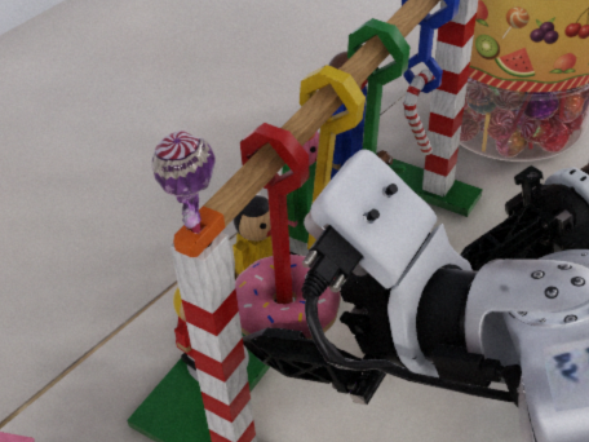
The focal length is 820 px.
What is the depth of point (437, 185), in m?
0.68
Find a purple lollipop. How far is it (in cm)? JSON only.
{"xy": [190, 157], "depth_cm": 33.3}
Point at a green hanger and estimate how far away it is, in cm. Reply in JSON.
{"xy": [386, 76], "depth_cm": 48.3}
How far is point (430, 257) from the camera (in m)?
0.40
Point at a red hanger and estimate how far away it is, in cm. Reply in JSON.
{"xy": [262, 137], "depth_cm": 40.5}
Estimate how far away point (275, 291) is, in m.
0.50
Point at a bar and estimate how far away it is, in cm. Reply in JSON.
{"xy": [234, 194], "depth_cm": 39.0}
